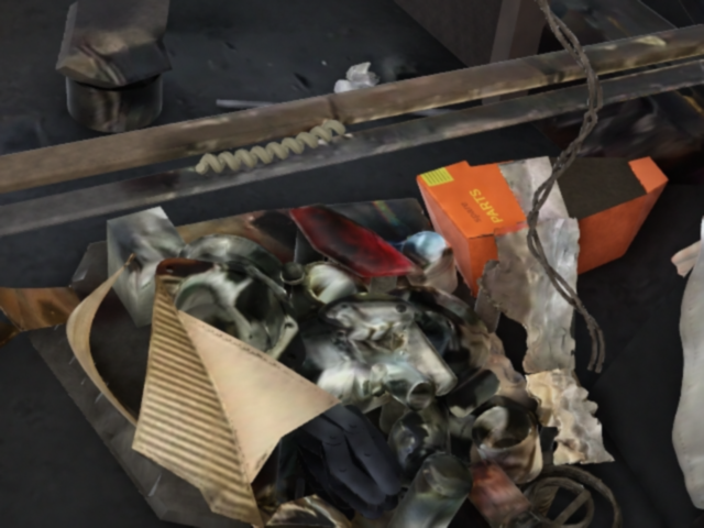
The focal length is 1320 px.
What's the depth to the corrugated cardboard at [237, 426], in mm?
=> 526mm.
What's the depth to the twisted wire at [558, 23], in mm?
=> 548mm.
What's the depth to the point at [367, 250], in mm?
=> 699mm.
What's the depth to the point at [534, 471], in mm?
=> 640mm.
